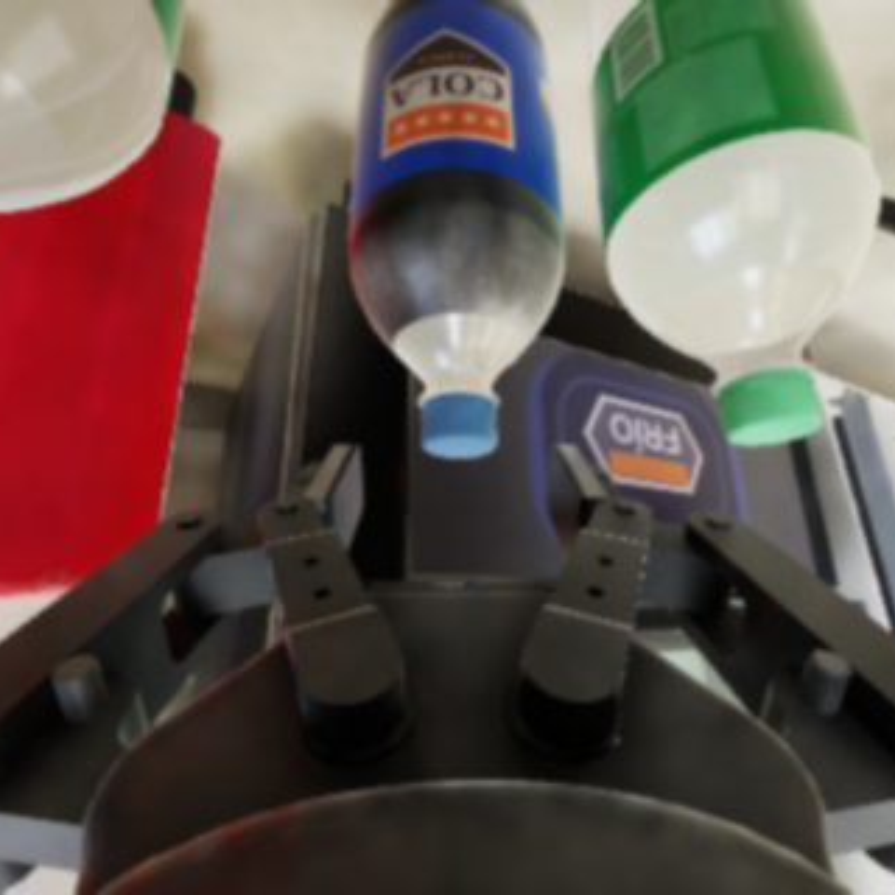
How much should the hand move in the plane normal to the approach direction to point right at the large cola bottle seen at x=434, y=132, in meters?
Aligning the claw with the large cola bottle seen at x=434, y=132 in the tool frame takes 0.006 meters left and 0.103 meters up.
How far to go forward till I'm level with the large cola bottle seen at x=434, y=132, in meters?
0.079 meters ahead.
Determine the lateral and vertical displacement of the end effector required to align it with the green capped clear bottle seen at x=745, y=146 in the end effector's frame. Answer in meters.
Move the gripper 0.091 meters right and 0.093 meters up.
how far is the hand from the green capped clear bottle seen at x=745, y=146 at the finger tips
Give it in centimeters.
13.6 centimeters in a straight line.
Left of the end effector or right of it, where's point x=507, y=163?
Right, that's it.
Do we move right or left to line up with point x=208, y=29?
Looks like left.
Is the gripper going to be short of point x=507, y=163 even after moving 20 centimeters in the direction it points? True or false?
False.
